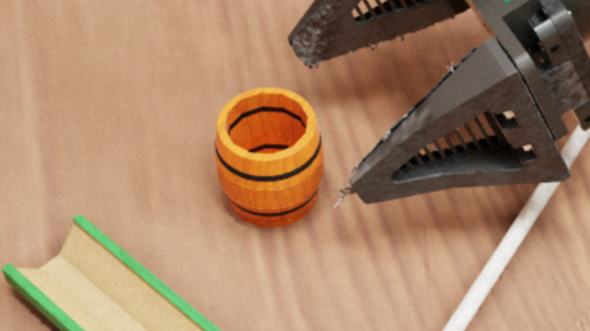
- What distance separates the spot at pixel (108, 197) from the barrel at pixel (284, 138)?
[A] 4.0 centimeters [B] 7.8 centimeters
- B
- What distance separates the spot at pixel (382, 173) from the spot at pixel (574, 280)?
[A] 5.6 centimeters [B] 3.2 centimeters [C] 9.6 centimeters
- C
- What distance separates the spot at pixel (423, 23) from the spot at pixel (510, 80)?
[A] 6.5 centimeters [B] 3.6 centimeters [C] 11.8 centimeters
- C
